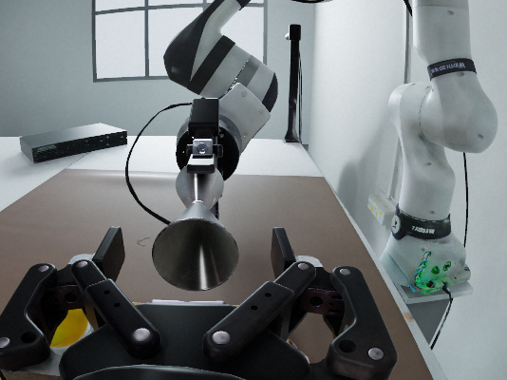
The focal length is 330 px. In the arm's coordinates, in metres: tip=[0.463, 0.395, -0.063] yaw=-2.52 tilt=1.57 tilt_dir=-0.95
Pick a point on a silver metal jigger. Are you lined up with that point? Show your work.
Silver metal jigger: pixel (201, 245)
Going straight down, the gripper lands at: (198, 262)
Gap right in the image ≈ 0.001 m
Gap up in the image ≈ 0.014 m
Image right, in the arm's axes = (cos(yaw), sin(yaw)) = (cos(-2.52), sin(-2.52)) = (-0.813, -0.582)
Image up, in the arm's axes = (-sin(yaw), cos(yaw)) = (0.582, -0.813)
Move = gap right × image right + gap up × image up = 0.001 × (-0.813, -0.582) + 0.014 × (0.582, -0.813) = (0.007, -0.012) m
New position = tip + move = (0.463, 0.395) + (0.007, -0.012) = (0.470, 0.383) m
Distance to move = √(0.007² + (-0.012)²) = 0.014 m
Lined up (within 0.02 m)? 0.014 < 0.02, so yes
